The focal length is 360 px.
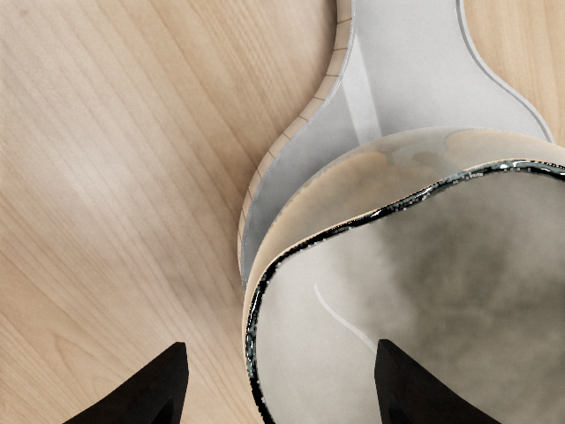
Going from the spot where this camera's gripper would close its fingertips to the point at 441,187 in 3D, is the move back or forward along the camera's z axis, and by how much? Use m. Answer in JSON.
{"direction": "back", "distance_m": 0.029}

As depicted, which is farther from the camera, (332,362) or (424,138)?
(332,362)

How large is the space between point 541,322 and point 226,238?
0.14m

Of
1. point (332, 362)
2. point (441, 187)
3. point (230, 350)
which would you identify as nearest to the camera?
point (441, 187)

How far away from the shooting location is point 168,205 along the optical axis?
0.16m

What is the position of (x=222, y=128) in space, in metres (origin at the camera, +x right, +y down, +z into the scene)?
(-0.025, -0.035, 0.152)

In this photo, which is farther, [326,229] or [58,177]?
[58,177]

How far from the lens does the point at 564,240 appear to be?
136 mm

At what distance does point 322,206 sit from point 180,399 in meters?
0.07

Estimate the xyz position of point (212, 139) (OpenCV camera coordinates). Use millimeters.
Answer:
(-30, -31, 153)

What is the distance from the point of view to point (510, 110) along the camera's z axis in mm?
160

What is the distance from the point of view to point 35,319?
0.17 meters

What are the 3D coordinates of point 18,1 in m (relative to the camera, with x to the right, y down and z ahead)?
(-0.091, -0.073, 0.123)

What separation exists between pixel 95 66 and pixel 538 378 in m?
0.21

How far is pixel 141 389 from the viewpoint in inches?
3.04

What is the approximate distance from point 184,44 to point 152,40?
0.01 m

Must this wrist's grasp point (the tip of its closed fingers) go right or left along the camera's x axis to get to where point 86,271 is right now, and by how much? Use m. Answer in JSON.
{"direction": "left", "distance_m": 0.089}

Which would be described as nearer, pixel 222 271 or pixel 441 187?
pixel 441 187

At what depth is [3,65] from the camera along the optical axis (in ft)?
0.42

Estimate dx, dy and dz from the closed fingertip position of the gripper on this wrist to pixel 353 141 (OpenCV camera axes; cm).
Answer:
(3.1, -7.3, 4.4)

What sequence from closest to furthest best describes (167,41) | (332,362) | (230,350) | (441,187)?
1. (441,187)
2. (167,41)
3. (332,362)
4. (230,350)

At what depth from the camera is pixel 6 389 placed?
178 millimetres

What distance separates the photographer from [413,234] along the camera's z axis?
6.52 inches

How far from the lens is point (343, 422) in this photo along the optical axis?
15.6cm

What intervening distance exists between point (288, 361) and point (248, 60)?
0.422 ft

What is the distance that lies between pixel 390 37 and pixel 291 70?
40 millimetres

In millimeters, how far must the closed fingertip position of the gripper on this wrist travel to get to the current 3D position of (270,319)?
45
